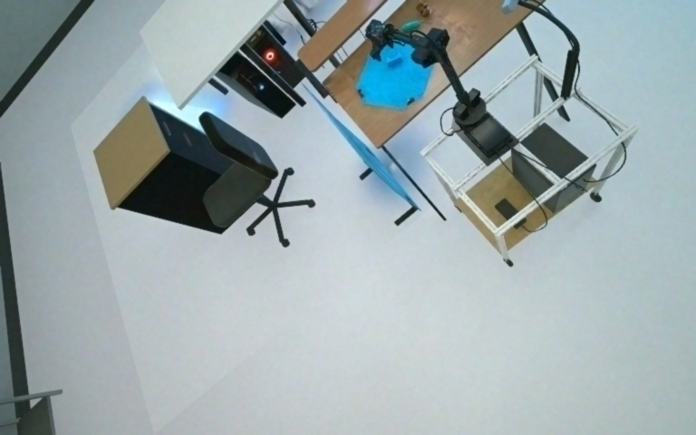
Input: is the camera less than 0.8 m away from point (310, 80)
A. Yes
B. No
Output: B.
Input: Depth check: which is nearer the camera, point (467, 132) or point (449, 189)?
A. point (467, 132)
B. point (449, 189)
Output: A.
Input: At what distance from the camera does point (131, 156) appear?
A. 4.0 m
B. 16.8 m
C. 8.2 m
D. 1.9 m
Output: D.
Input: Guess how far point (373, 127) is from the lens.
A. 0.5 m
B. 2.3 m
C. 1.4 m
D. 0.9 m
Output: C.
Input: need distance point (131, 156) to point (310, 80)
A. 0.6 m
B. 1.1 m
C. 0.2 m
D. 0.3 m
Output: B.
